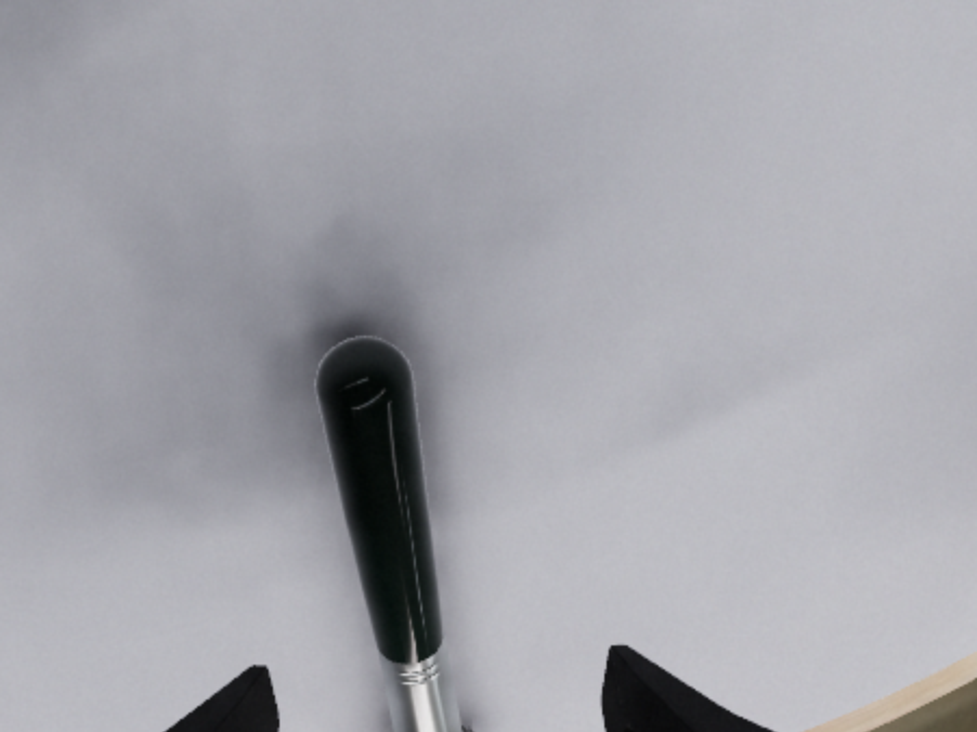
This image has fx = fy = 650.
Q: Is the black makeup brush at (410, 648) less than 3 inches from where the fingers end?
A. Yes B. No
A: A
Q: Is the spot at (841, 694) less than 6 inches from where the fingers end?
A. No B. Yes
A: A
Q: Is the spot at (967, 577) less than 16 inches from where the fingers end?
A. Yes B. No
A: A
Q: Is the spot at (425, 195) less than 1 inch from where the fingers end?
A. Yes B. No
A: B
